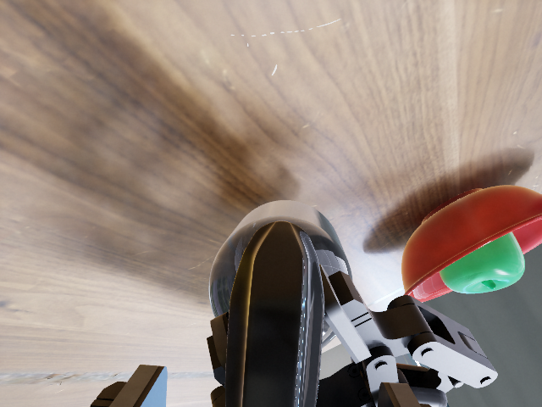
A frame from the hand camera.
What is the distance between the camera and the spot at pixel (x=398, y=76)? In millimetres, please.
264 mm or so.
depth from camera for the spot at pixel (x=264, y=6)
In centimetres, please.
Estimated at 18.8 cm.
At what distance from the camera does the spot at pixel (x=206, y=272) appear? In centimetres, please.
Roughly 38.6 cm from the viewpoint.
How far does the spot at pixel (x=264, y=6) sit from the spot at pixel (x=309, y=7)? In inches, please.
That's roughly 0.7 in.
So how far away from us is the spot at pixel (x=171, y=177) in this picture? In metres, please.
That's 0.258 m.
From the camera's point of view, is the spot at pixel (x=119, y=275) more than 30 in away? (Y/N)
N
